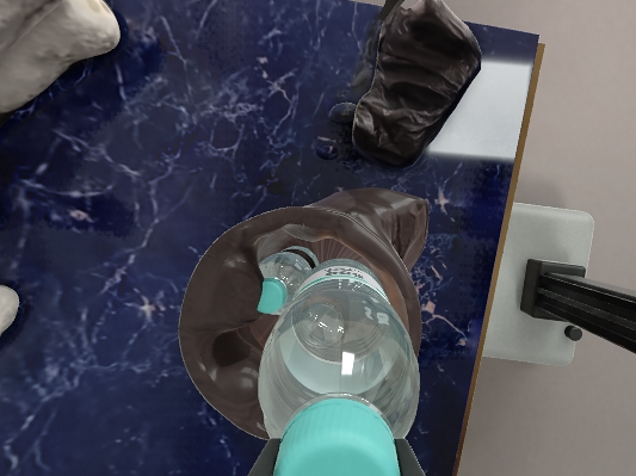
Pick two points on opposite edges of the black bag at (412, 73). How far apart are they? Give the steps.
Physical size ≈ 22.8 cm
Edges: (360, 154), (453, 13)
Size in pixels = √((453 − 360)² + (154 − 13)²) = 169 px
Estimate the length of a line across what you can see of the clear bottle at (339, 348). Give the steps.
Physical size ≈ 5.6 cm
Edges: (263, 348), (412, 348)
Size in pixels = 412 − 263 = 149 px
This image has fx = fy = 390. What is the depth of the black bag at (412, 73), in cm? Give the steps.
Distance = focal length × physical size / size in pixels = 390 × 22.8 / 169 = 52.6 cm
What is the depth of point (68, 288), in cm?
58.1
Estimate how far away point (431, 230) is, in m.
0.57
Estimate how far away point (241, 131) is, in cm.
56.9
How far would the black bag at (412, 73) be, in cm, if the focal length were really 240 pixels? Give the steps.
Distance = focal length × physical size / size in pixels = 240 × 22.8 / 169 = 32.4 cm
